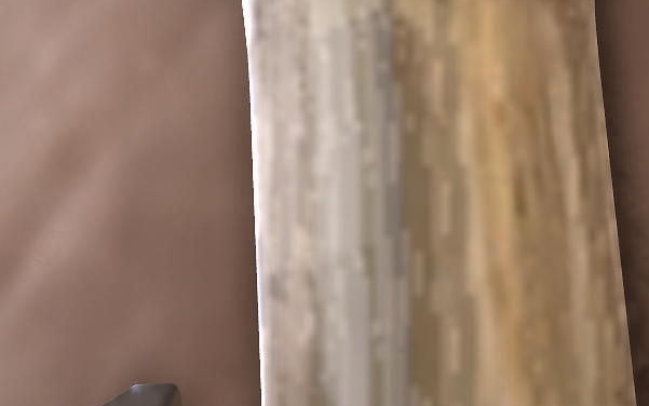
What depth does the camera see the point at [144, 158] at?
14.7 centimetres
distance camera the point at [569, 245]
10.1 centimetres
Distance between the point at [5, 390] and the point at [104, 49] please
4.3 centimetres
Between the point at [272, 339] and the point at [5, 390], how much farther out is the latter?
4.1 centimetres
